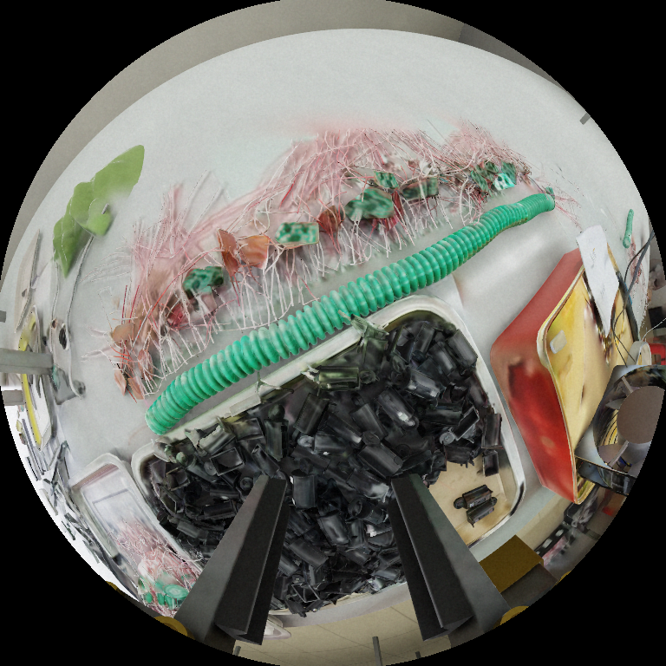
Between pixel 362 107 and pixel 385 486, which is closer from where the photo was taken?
pixel 385 486

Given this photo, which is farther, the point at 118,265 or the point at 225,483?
the point at 118,265

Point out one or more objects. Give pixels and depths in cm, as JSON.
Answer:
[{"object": "green bag", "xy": [128, 174], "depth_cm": 19.9}, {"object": "black housing", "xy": [307, 497], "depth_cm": 12.3}, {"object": "long green ribbed cylinder", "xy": [375, 202], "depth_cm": 16.2}]

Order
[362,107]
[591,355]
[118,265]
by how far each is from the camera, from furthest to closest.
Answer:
1. [362,107]
2. [118,265]
3. [591,355]

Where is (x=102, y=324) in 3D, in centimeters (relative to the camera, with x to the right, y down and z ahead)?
(-27.7, -1.0, 18.1)

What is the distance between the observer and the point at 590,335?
11.8cm

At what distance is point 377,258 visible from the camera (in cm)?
18.6

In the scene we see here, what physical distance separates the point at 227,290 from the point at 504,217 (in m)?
0.273

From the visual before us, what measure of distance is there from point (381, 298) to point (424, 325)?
38 millimetres

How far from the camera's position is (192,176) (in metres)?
0.200

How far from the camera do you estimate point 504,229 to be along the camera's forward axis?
0.572 ft

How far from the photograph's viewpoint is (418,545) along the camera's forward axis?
0.147ft

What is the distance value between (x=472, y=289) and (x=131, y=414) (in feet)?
1.199

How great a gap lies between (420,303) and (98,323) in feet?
1.163

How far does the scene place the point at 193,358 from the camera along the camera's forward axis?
0.178 meters

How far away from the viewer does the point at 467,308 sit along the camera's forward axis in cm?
18.2

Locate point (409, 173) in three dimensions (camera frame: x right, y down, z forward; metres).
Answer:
(0.082, -0.171, 0.198)

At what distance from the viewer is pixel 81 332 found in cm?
18.0
